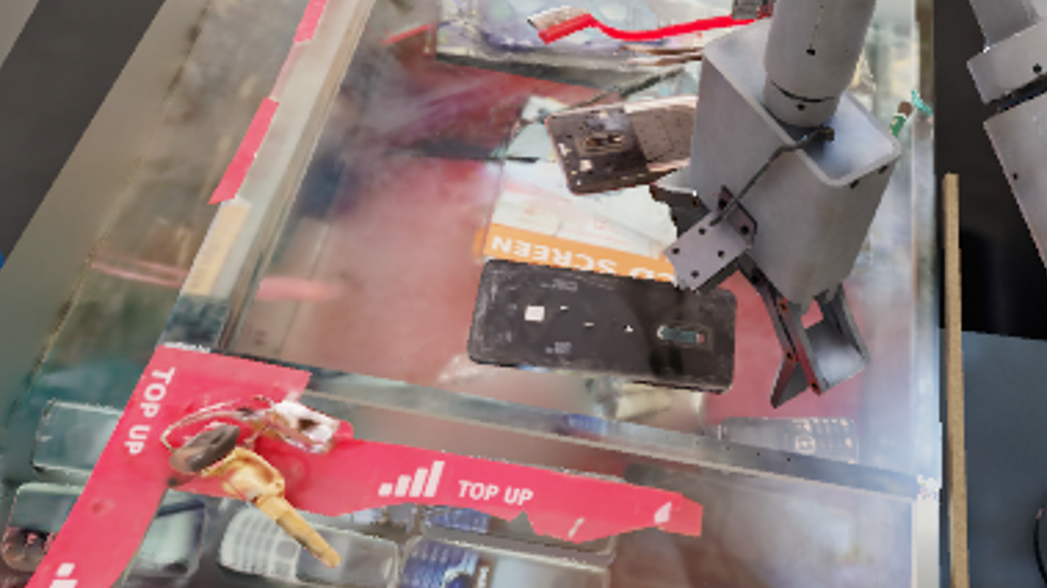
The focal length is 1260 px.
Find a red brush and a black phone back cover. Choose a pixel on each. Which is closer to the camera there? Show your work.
Red brush: pixel (564, 26), depth ≈ 92.4 cm
Black phone back cover: pixel (578, 305), depth ≈ 77.8 cm
Depths: 77.8 < 92.4
Closer to the camera: black phone back cover
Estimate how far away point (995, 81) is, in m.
0.456
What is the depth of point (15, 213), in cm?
166.0
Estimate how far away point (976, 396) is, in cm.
139.3
